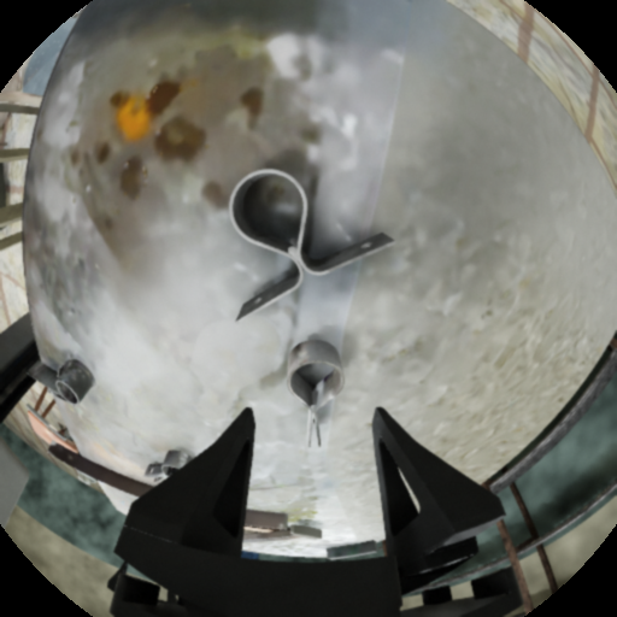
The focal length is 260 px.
Please report the distance between the lens and the long dark metal bar near (131, 487). Answer in inches. Answer in JSON.
=> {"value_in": 11}
Please report the distance between the lens and the dark grey hollow cylinder near (81, 381). Answer in inches. Answer in JSON.
=> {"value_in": 7}
Please report the distance between the lens and pixel (377, 176). Answer in inches. Answer in JSON.
=> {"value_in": 5}
Please report the distance between the lens and the dark grey bar near (362, 547). Answer in inches. Answer in JSON.
=> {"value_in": 18}
Please report the distance between the lens and pixel (458, 89). Answer in inches. Answer in JSON.
=> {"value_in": 4}
